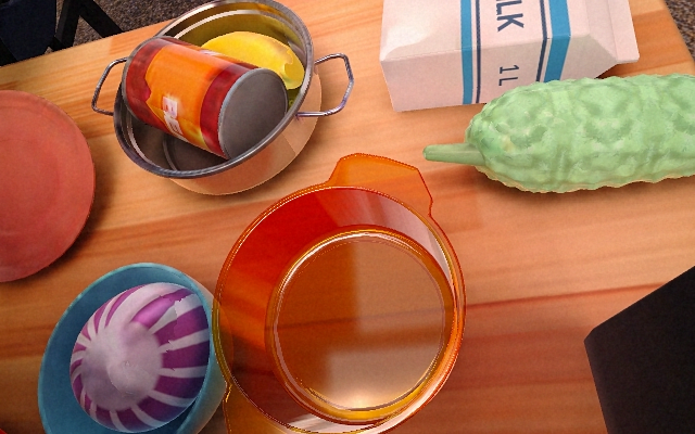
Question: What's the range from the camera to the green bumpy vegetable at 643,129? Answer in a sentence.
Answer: The range from the camera to the green bumpy vegetable at 643,129 is 5.5 in.

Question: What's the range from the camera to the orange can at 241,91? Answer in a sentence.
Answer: Looking through the camera, the orange can at 241,91 is about 7.2 in away.

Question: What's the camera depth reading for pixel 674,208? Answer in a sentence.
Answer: From the viewpoint of this photo, pixel 674,208 is 6.4 in away.

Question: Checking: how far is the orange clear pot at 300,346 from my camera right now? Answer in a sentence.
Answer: From the viewpoint of this photo, the orange clear pot at 300,346 is 6.9 in away.

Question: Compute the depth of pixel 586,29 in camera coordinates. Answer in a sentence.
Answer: The distance between the lens and pixel 586,29 is 6.2 in.

